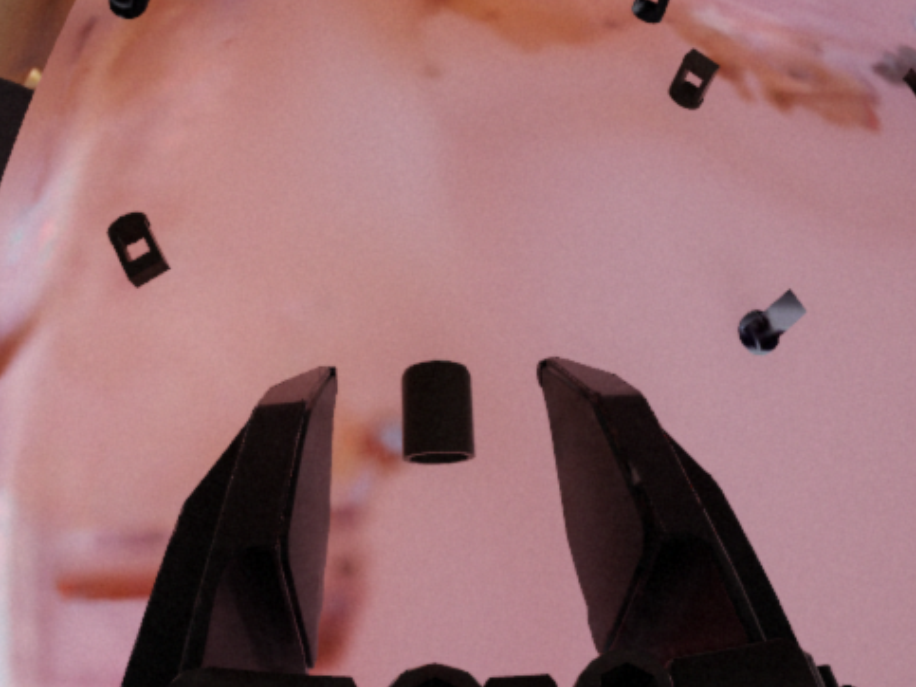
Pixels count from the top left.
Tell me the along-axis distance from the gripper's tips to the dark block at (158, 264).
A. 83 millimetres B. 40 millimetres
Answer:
B.
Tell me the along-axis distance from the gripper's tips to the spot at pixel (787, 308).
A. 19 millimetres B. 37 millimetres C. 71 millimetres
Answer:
A.
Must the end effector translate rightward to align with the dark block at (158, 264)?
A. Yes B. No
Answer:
B.
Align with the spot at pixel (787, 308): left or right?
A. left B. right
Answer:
B.
